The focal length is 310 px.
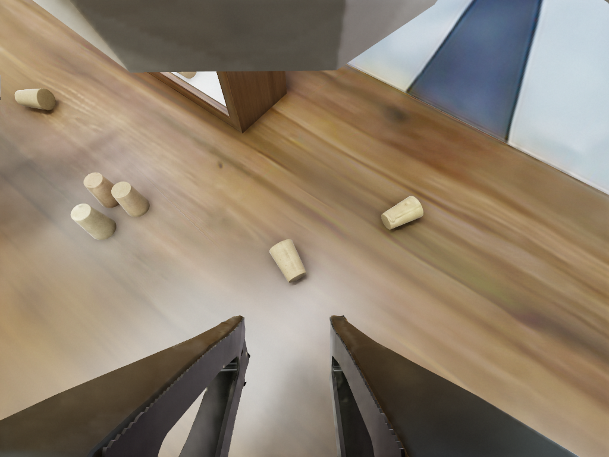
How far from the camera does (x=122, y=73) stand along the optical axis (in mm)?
366

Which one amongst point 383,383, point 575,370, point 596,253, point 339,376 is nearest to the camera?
point 383,383

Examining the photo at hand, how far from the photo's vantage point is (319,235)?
0.277m

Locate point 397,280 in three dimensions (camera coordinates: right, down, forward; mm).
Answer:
(77, 43, 260)

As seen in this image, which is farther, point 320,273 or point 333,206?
point 333,206

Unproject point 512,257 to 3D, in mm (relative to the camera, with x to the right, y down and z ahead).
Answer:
(177, 25, 268)

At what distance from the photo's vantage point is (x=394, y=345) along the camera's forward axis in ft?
0.782

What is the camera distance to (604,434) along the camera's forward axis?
0.701 feet

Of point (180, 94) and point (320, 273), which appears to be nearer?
point (320, 273)

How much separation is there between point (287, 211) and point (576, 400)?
25.7cm

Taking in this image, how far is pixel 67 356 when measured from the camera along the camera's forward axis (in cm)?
23.5

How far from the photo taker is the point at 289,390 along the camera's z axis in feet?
0.740

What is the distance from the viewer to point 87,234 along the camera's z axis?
278 mm

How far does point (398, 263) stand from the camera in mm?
266

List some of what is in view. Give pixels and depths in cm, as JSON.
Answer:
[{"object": "pale cork", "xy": [96, 228], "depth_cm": 26.1}, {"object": "tan cork", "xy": [284, 249], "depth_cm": 25.1}]

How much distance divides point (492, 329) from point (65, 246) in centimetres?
36.0

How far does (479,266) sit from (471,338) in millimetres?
60

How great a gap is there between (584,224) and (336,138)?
0.239 metres
